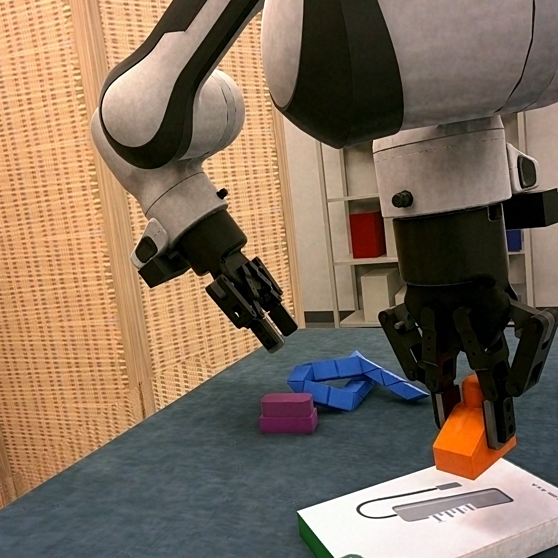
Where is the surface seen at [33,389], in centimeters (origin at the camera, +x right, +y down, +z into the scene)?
(-61.2, 27.4, 141.3)

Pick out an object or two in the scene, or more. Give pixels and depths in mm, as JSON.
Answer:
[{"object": "blue snake puzzle", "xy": [301, 384], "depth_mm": 707}]

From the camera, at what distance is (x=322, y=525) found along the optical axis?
44.0cm

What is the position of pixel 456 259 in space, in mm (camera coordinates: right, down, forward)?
(115, -13, 369)

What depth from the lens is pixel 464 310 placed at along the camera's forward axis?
38.6 centimetres

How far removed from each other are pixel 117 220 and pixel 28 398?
0.54 meters

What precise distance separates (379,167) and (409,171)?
0.03 meters

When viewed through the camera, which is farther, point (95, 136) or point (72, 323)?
point (72, 323)

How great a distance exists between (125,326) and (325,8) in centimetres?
113.6

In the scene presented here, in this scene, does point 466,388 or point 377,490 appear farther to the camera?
point 377,490

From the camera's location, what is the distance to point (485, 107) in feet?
0.94

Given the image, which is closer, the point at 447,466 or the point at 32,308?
the point at 447,466

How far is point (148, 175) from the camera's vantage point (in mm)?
638

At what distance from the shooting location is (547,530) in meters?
0.41

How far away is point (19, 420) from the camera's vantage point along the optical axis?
145.0cm

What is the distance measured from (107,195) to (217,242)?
696 millimetres

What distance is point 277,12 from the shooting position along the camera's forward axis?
260 mm

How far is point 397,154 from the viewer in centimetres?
36.9
